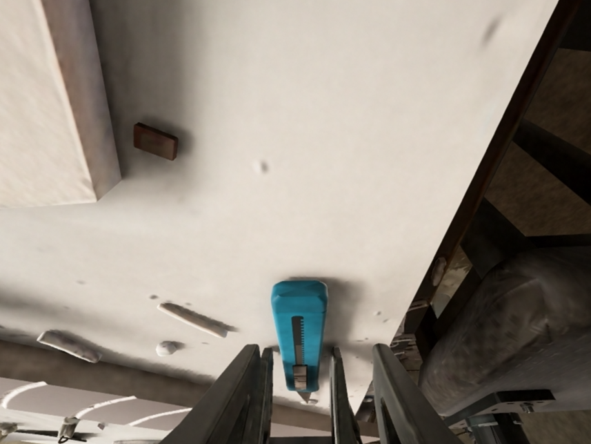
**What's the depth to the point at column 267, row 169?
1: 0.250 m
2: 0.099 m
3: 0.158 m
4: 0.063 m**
4

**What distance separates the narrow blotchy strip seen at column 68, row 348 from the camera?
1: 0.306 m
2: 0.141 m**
2

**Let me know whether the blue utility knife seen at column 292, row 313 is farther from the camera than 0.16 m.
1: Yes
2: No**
2

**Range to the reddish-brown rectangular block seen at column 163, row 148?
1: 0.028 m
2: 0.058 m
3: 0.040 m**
2

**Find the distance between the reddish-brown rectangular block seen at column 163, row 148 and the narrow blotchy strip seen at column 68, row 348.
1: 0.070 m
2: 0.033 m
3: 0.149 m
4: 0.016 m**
3

